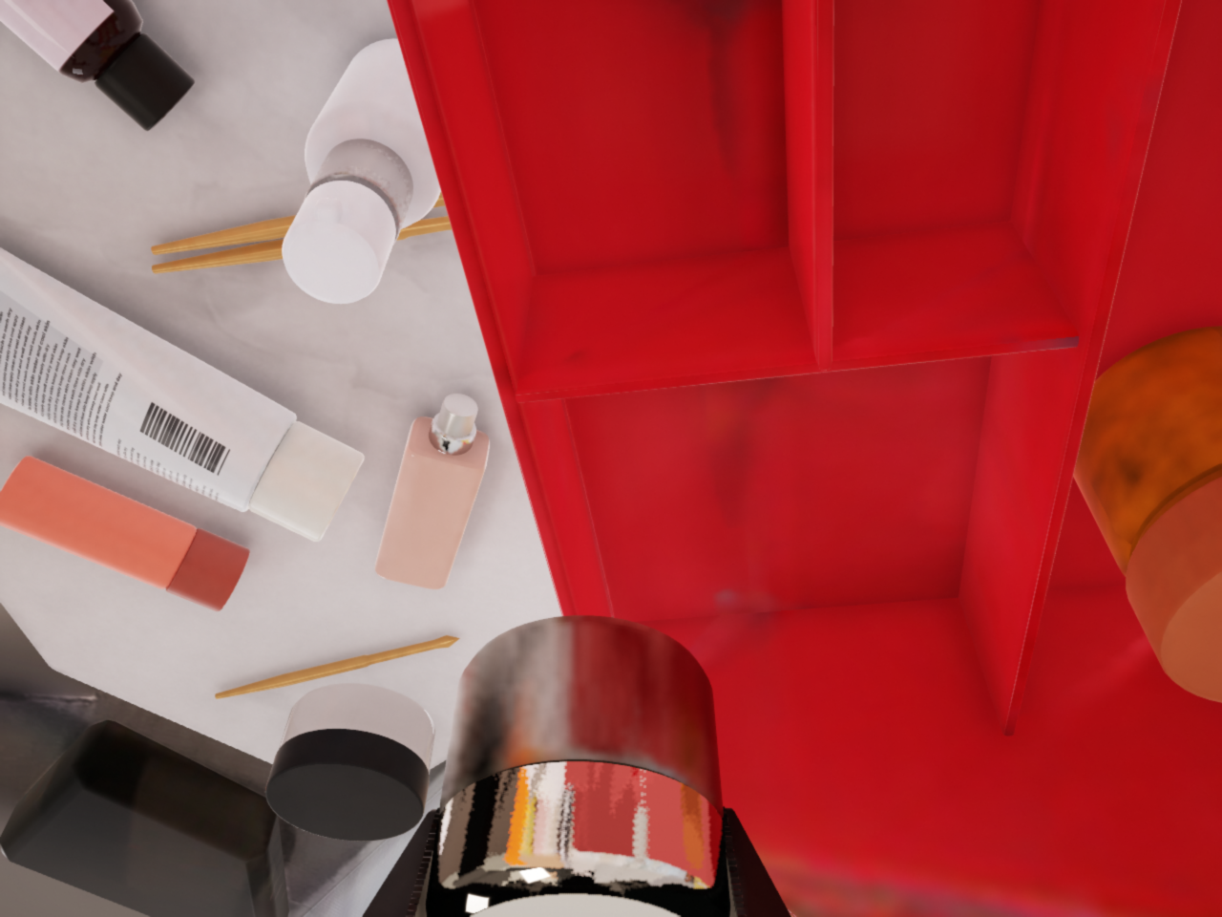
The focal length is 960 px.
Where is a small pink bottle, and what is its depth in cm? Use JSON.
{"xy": [422, 521], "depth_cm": 40.2}
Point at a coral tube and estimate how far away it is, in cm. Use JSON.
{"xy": [152, 540], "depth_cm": 41.6}
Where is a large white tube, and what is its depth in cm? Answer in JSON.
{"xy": [225, 437], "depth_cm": 36.0}
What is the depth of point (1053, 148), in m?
0.148
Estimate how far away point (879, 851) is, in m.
0.196
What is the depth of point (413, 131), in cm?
26.1
